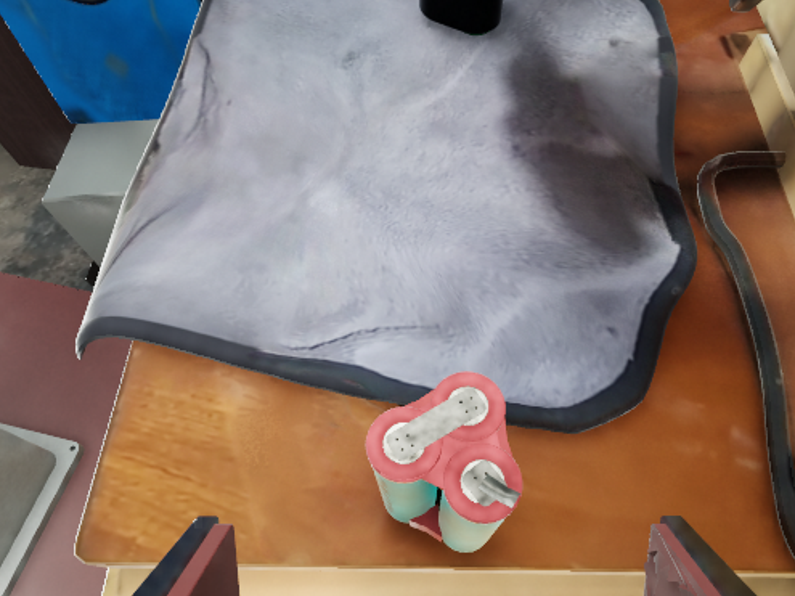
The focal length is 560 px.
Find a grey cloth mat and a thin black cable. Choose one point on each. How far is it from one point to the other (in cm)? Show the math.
Grey cloth mat: at (513, 146), depth ≈ 26.3 cm
Thin black cable: at (713, 217), depth ≈ 24.3 cm
Gap in the image plane ≈ 9.2 cm
Depth gap = 26.3 - 24.3 = 2.0 cm
Total distance = √(gap in the image plane² + depth gap²) = √(9.2² + 2.0²) = 9.4 cm
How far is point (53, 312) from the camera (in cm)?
75.8
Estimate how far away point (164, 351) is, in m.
0.22
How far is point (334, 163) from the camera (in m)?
0.26
